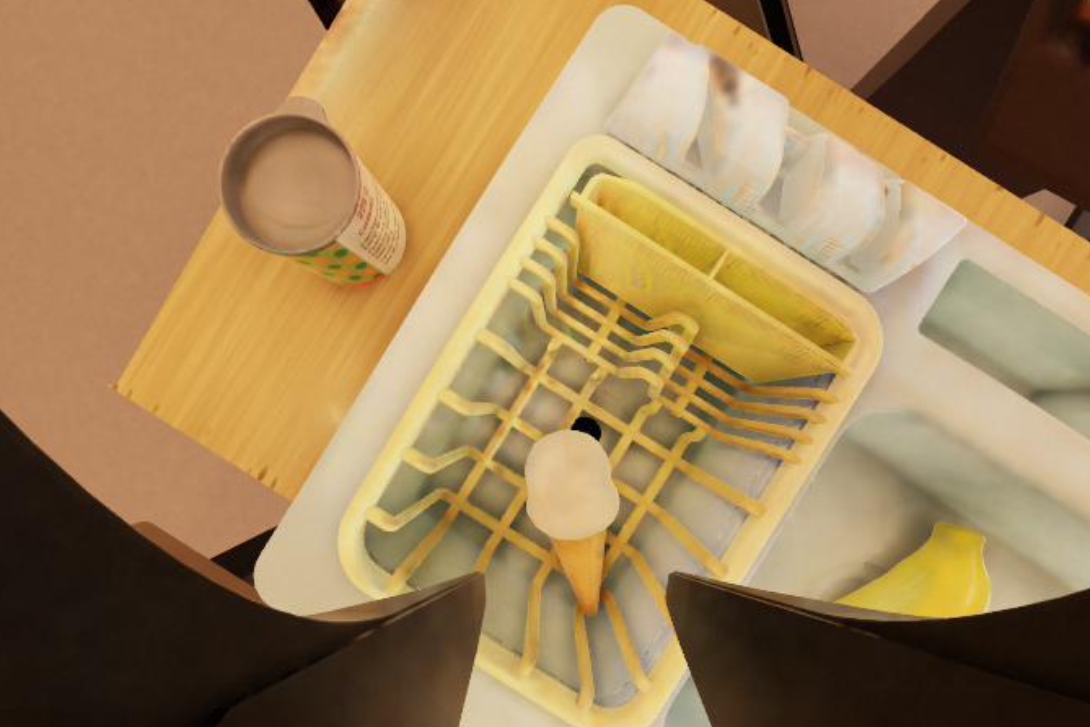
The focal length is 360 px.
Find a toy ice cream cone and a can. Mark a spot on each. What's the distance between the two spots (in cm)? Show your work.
Toy ice cream cone: at (558, 471), depth: about 14.2 cm
Can: at (315, 170), depth: about 16.9 cm
Difference in the image plane: about 17.6 cm
Depth difference = 16.9 - 14.2 = 2.7 cm
Total distance = sqrt(difference in the image plane^2 + depth difference^2) = sqrt(17.6^2 + 2.7^2) = 17.8 cm
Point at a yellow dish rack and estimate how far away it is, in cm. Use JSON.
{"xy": [797, 302], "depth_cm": 13.1}
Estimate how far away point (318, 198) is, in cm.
16.9
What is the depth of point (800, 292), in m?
0.13
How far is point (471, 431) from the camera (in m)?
0.19
